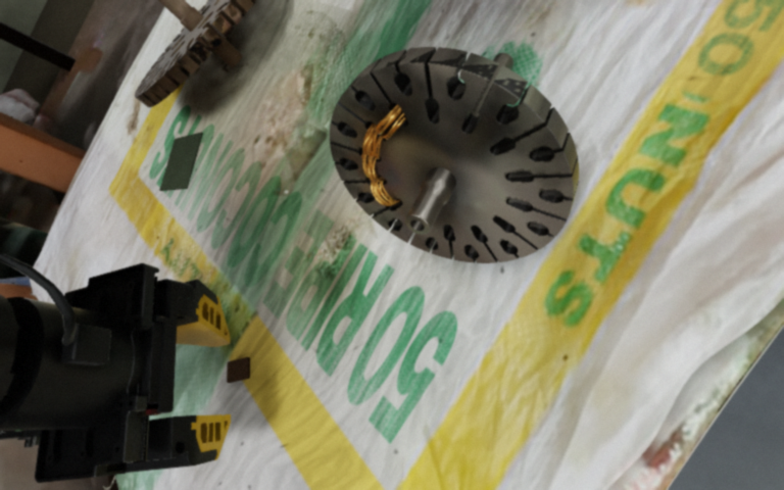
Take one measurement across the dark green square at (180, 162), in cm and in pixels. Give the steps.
True size ≈ 5.7 cm
Opposite edges: (173, 189), (189, 134)
Apparent size = √((189 - 173)² + (189 - 134)²) = 57 px
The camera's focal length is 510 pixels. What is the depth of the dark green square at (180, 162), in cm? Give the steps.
Distance from the camera = focal length · true size / apparent size = 510 · 5.7 / 57 = 51.0 cm
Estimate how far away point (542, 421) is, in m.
0.258
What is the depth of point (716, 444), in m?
0.471
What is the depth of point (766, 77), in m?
0.239
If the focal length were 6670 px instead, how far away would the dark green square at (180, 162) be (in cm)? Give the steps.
Distance from the camera = focal length · true size / apparent size = 6670 · 5.7 / 57 = 667.0 cm
